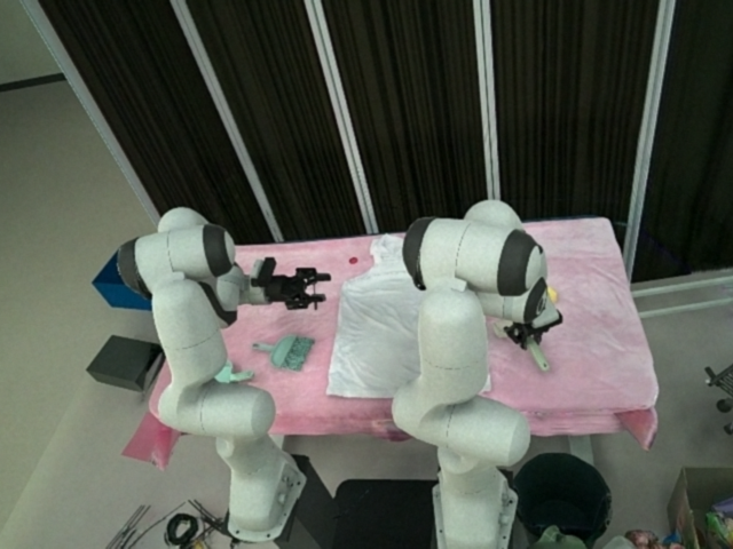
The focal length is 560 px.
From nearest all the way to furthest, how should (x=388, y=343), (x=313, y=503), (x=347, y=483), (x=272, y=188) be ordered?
(x=313, y=503) < (x=388, y=343) < (x=347, y=483) < (x=272, y=188)

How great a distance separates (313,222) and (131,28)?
1.028 m

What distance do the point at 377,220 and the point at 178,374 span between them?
4.530 ft

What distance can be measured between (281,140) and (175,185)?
0.442 m

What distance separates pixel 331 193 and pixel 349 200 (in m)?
0.084

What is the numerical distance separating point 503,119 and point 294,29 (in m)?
0.738

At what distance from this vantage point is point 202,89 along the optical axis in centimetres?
208.2

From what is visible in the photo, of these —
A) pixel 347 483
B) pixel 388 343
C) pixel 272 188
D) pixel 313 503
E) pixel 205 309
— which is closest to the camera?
pixel 205 309

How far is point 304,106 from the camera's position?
2013 mm

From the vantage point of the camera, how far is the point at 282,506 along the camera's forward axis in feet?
4.342

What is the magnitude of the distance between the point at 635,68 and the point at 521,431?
115.4 centimetres

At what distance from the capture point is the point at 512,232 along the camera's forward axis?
0.834 meters

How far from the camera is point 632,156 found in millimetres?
1755

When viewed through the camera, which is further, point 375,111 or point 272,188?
point 272,188

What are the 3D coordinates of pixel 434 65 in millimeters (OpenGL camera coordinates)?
(217, 666, -1779)

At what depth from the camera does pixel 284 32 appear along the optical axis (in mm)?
1819

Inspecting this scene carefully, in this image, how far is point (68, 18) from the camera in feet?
5.114

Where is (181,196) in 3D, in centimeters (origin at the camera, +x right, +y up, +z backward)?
(-67.7, 28.7, -205.0)

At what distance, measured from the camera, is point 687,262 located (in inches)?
80.20

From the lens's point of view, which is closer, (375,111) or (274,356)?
(274,356)

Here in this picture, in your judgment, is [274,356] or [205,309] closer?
[205,309]

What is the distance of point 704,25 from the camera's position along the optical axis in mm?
1426

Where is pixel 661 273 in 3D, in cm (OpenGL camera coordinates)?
(110.0, 0.2, -208.0)
